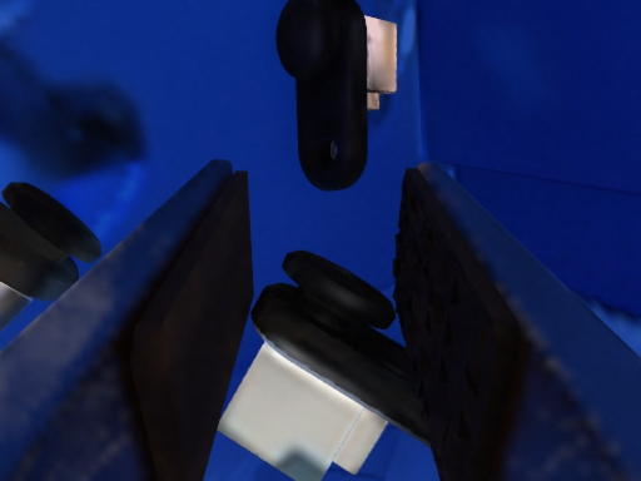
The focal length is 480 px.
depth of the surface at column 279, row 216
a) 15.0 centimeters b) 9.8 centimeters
a) 15.0 centimeters
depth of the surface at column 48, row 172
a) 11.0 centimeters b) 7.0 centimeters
a) 11.0 centimeters
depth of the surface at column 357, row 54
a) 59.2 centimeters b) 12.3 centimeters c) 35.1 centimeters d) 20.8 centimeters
b) 12.3 centimeters
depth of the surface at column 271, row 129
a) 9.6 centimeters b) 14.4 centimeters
b) 14.4 centimeters
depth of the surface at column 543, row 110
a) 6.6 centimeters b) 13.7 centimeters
b) 13.7 centimeters
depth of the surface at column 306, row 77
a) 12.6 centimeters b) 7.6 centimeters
a) 12.6 centimeters
